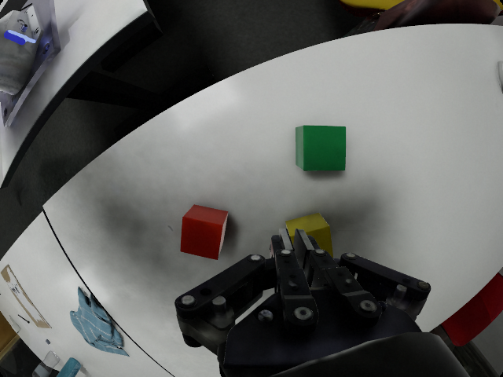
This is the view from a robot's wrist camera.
Input: what move, relative to the hand itself, reaches the green block @ (314, 152)
A. 36 mm left, 66 mm down, 71 mm forward
B. 36 mm right, 66 mm up, 71 mm forward
C. 36 mm left, 66 mm up, 71 mm forward
D. 36 mm right, 66 mm down, 71 mm forward
Output: B
Input: Which horizontal and vertical shift centers the end effector on the surface at (190, 184)?
A. 115 mm right, 20 mm up
B. 115 mm left, 20 mm up
Output: B
Input: By how much should the gripper move forward to bring its tips level with the surface at (224, 200)?
A. 123 mm
B. 73 mm
Output: A
Input: how far left right up down to get on the surface at (266, 86)
A. 13 mm left, 148 mm down
B. 13 mm left, 148 mm up
Output: B
Input: Advance the TCP 220 mm along its approach direction: would it remain short of the surface at (190, 184)?
A. No
B. Yes
Output: A
Input: In the direction the fingers point, how far is the red block @ (213, 223) ahead of the jaws?
A. 74 mm
B. 21 mm
C. 39 mm
Output: A
Input: Relative to the TCP, is the red block @ (213, 223) off to the right?
A. Yes
B. No
Output: B
Input: How far should I advance the hand so its fingertips are level with the surface at (266, 86)?
A. 119 mm
B. 261 mm
C. 570 mm
Output: A
